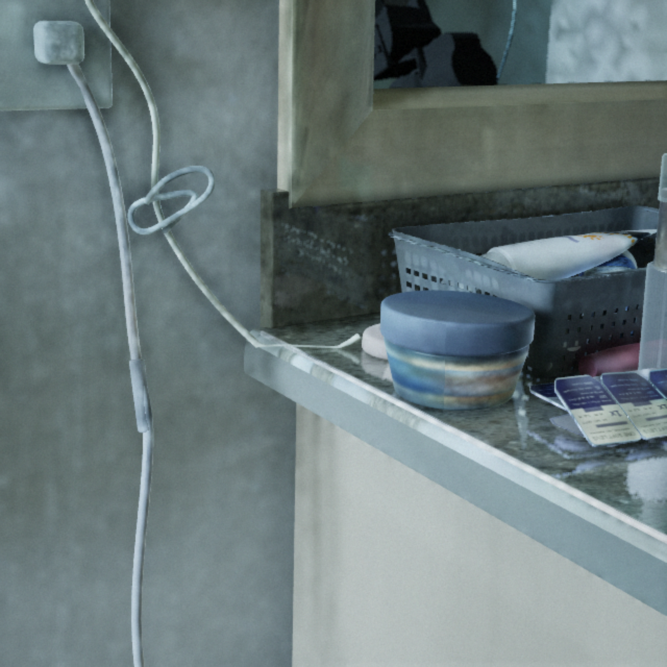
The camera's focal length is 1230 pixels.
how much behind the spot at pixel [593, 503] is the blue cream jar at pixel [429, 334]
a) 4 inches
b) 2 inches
a
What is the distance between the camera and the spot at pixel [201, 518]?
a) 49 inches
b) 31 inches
b
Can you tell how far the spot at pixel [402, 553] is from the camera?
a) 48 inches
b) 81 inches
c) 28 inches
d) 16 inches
c
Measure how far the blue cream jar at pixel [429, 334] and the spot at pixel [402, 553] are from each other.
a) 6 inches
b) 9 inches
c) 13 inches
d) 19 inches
a
